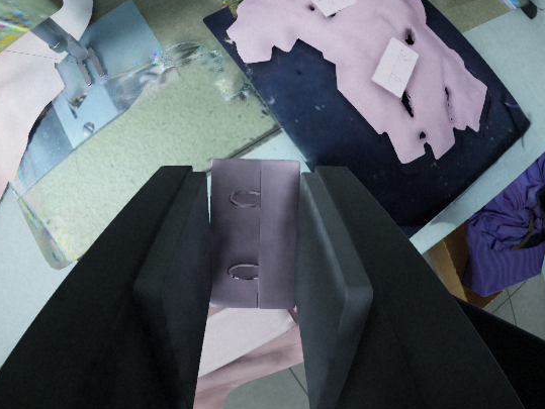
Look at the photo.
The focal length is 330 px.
In the real scene, the spot at pixel (483,189) and the spot at pixel (277,382) are separated by 96.9 centimetres, point to point.
The sewing machine slide plate seen at (48,151) lies at roughly 17.4 centimetres from the camera.
Depth-wise, of the dark mat seen at (414,195) and the spot at pixel (277,382), the nearer is the dark mat seen at (414,195).
Between the spot at pixel (287,384) and the spot at pixel (229,298), the one more in the foreground is the spot at pixel (229,298).
In camera coordinates, the spot at pixel (152,382) has a depth of 3.3 centimetres.
In camera coordinates, the spot at pixel (138,166) has a depth of 17.8 centimetres.
Depth-wise, of the spot at pixel (379,68) and the spot at pixel (483,189), the nearer is the spot at pixel (379,68).
The real-world distance between the dark mat seen at (414,195) and the spot at pixel (152,382) is approximately 18.4 centimetres.
